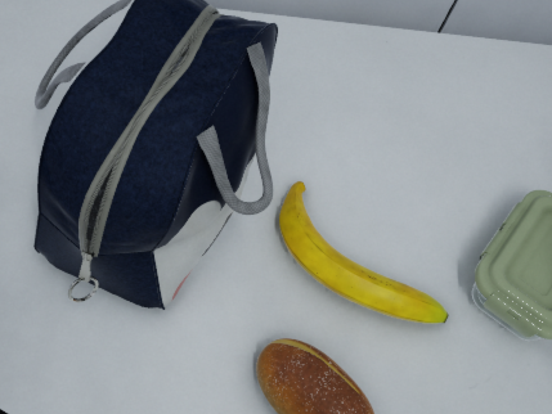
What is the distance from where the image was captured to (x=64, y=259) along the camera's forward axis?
0.694 m

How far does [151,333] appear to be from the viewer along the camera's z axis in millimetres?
710

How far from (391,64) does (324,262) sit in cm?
31.4

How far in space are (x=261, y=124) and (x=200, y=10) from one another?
0.353 feet

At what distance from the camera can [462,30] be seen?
1.024 metres

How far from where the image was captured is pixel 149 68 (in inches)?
23.61

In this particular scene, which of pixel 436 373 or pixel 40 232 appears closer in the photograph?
pixel 40 232

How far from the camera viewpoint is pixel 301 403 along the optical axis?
0.663 m

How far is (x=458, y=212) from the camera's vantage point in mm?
854

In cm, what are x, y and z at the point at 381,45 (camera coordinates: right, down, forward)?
(12.8, -19.6, 96.3)

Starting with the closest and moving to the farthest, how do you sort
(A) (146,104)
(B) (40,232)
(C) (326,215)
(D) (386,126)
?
(A) (146,104) < (B) (40,232) < (C) (326,215) < (D) (386,126)

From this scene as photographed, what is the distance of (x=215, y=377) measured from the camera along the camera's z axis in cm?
70.2

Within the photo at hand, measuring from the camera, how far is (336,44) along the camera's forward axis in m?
0.949

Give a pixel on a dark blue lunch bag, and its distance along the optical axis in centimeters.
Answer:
(173, 188), 58.5 centimeters

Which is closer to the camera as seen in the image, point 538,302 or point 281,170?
point 538,302

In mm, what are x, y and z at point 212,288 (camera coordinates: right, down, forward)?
(-59, 77, 746)

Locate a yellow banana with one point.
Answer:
(407,301)

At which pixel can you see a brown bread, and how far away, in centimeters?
(297, 394), 66.4 centimeters

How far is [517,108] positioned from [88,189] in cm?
57.4

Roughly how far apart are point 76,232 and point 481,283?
1.241ft
